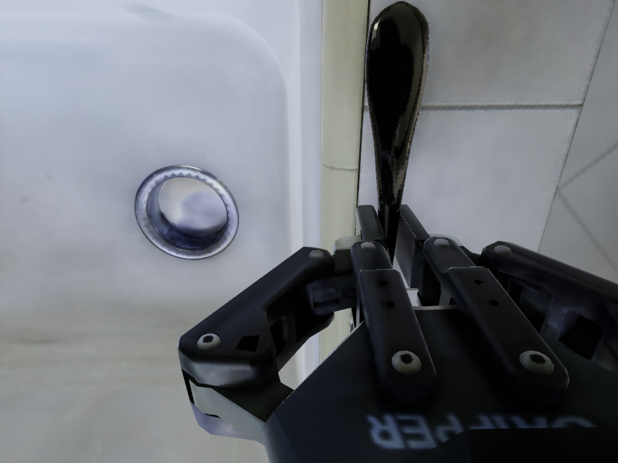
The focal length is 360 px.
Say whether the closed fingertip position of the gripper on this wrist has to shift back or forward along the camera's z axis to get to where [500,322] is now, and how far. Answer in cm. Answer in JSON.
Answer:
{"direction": "back", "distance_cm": 8.9}

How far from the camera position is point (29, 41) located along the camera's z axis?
0.31 m

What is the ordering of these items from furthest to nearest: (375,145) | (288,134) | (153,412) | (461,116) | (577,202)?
(153,412) → (288,134) → (577,202) → (461,116) → (375,145)

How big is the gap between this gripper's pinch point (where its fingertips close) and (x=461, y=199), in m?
0.06

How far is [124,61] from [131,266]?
0.728ft

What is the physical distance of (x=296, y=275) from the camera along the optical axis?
110mm

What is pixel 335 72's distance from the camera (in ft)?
0.58

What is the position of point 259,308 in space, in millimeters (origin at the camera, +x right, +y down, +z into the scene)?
(-13, 20, 96)

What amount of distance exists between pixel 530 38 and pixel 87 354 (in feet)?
1.77

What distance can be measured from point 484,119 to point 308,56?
9.6 cm

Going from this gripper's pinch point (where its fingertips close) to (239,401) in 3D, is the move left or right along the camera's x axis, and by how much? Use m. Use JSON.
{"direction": "left", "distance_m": 0.050}

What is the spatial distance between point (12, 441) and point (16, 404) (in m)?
0.04

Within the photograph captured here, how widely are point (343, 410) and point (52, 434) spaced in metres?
0.48

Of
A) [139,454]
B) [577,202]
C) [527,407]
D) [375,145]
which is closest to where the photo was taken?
[527,407]

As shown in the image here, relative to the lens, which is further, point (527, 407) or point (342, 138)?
point (342, 138)

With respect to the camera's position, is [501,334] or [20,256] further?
[20,256]

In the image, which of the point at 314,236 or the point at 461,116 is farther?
the point at 314,236

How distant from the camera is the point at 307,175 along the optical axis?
0.725 ft

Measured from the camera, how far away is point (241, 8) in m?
0.25

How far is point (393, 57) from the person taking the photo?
134 mm

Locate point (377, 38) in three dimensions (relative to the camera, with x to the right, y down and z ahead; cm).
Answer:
(2.5, -7.0, 13.3)

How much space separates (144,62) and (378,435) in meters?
0.36

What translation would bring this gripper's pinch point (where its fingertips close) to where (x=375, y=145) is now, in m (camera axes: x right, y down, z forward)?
(-0.008, -0.031, -0.026)

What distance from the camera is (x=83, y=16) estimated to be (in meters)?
0.28

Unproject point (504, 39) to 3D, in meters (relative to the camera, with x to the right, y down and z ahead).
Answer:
(0.090, -0.089, 0.168)

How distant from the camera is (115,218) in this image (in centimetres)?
40.0

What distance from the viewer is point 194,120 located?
13.96 inches
